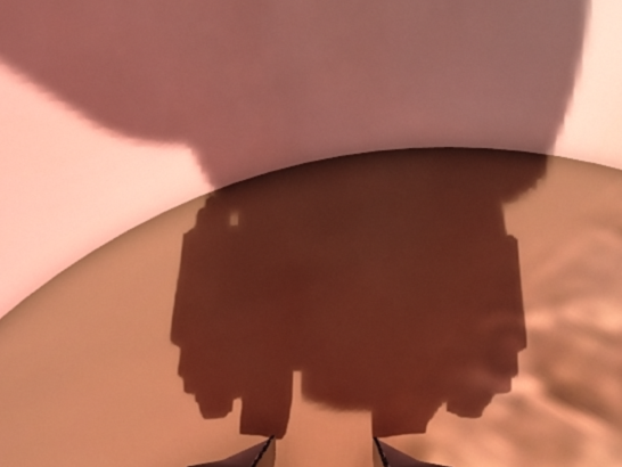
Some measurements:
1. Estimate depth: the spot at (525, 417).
13.7 cm
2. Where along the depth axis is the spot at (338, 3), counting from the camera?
14.3 cm
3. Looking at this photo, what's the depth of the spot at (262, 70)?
15.1 cm
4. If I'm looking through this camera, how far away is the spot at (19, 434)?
14.1 cm
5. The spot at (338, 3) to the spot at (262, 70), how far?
2.4 cm
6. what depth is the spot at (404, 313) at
15.1 cm
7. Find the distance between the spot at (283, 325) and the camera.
15.1 cm
